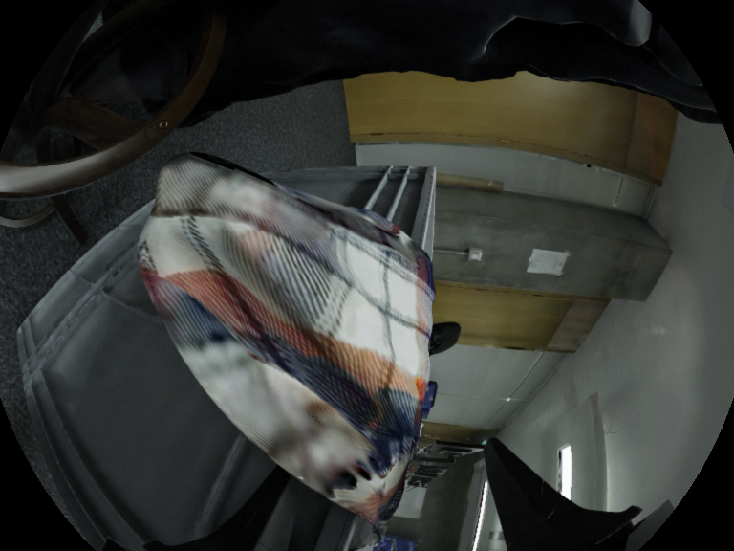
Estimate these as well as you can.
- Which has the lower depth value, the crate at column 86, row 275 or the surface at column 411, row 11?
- The surface at column 411, row 11
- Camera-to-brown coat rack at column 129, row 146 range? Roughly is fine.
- 0.11m
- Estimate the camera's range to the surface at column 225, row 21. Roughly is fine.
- 0.14m
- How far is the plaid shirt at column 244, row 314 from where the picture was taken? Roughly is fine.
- 0.10m
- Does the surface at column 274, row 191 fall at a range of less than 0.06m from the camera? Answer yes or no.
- No
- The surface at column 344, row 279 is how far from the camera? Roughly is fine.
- 0.11m
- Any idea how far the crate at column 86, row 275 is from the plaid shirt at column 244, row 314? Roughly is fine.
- 0.53m
